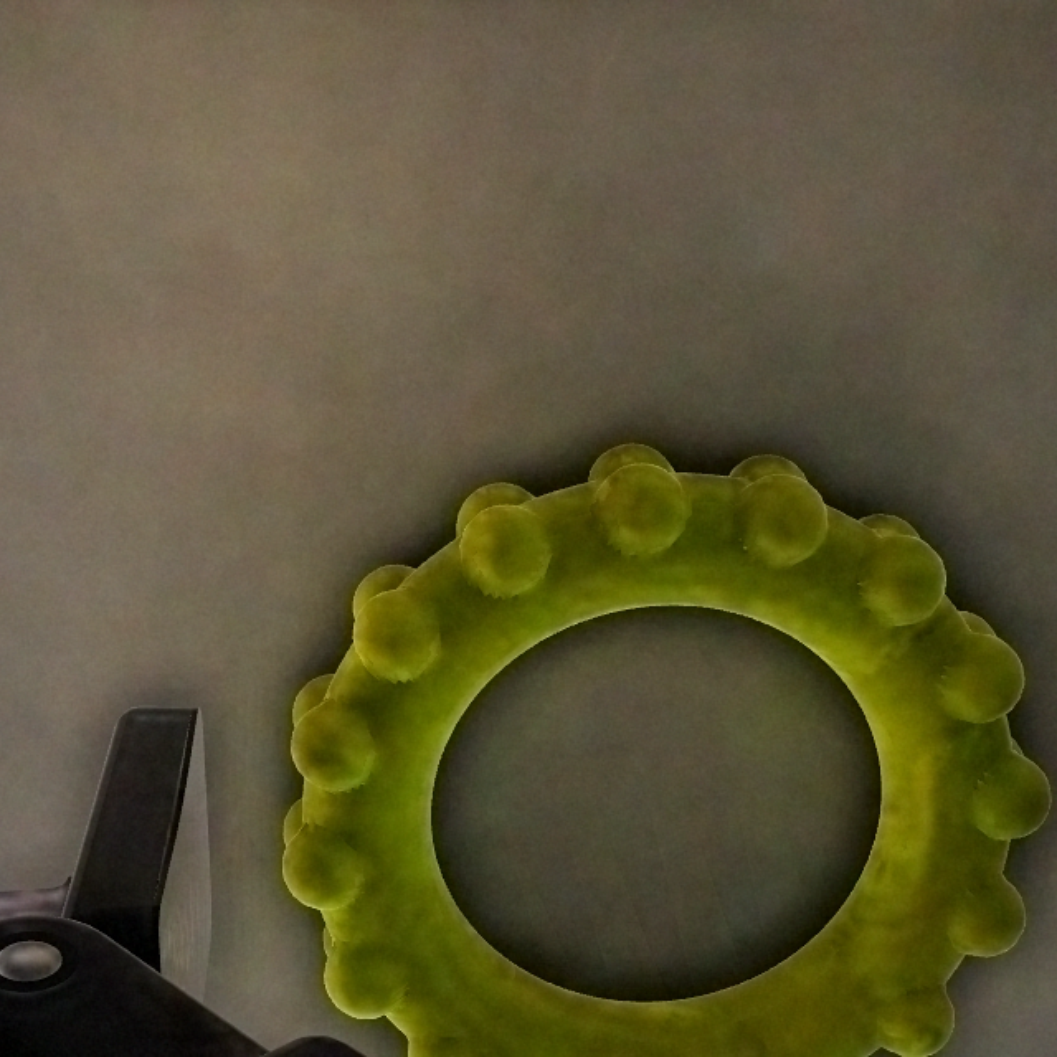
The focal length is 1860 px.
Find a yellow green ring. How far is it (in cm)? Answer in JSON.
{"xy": [958, 701], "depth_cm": 15.8}
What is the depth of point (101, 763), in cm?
17.3
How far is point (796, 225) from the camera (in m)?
0.16
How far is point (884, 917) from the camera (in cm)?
16.7
